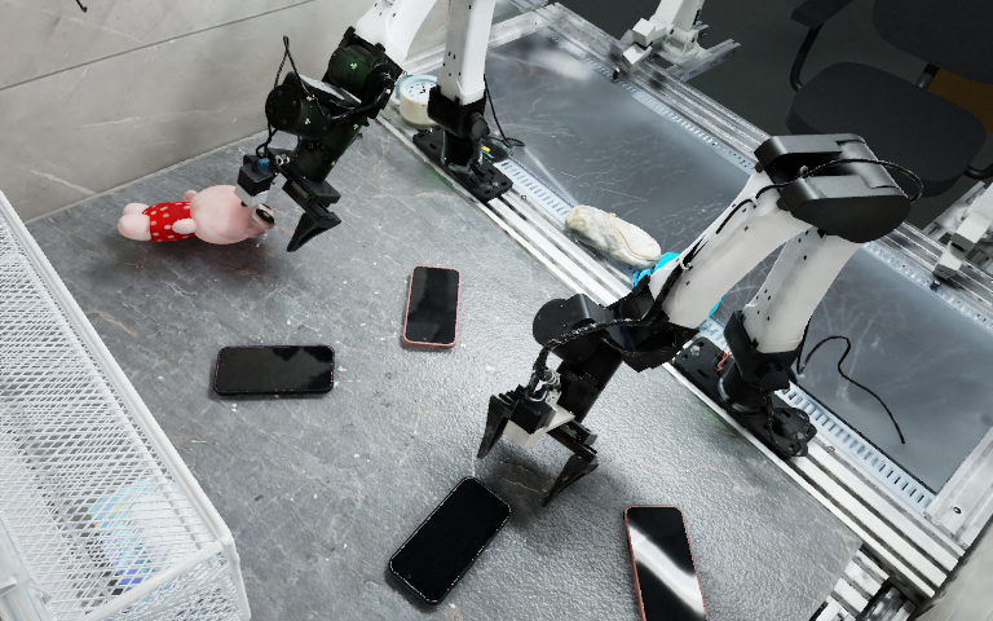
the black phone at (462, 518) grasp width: 6.9 centimeters
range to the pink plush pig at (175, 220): 105.4 centimeters
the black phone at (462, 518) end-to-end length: 14.5 centimeters
